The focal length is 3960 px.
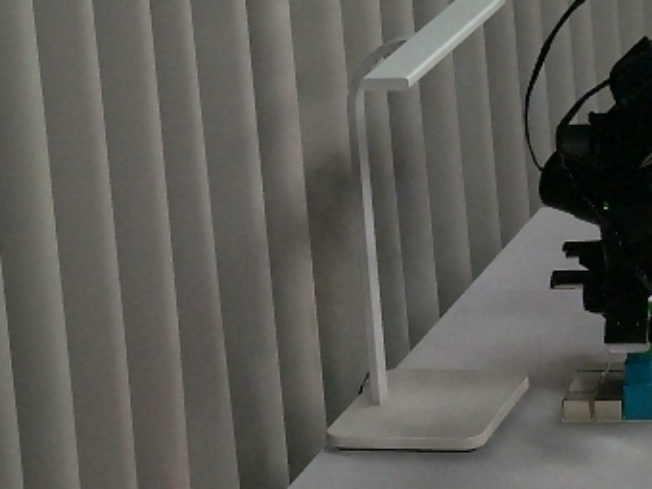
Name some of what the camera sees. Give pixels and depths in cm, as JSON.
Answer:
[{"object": "blue block", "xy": [647, 384], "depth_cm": 397.7}, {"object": "white lamp stand", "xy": [422, 422], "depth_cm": 399.2}]

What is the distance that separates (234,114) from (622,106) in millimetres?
379

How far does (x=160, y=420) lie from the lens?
3706mm

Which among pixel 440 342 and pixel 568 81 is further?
pixel 568 81

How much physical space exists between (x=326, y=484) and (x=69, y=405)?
508 millimetres

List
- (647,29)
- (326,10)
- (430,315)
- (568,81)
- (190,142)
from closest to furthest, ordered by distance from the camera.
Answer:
(190,142)
(326,10)
(430,315)
(568,81)
(647,29)

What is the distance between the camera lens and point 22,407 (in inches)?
135.25

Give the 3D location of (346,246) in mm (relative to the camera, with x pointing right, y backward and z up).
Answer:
(21, -4205, -2)

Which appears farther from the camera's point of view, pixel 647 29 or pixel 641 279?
pixel 647 29

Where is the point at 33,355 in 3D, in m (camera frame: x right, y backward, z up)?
(-0.253, -3.423, -0.096)

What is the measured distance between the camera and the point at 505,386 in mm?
4080

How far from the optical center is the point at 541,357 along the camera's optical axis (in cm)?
421.9

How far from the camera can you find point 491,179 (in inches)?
185.01

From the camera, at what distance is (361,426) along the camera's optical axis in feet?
13.113

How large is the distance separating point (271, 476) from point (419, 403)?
0.581 feet

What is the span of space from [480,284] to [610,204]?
614 millimetres

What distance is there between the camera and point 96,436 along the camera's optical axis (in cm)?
357.6

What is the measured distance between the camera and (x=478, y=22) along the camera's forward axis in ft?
13.085
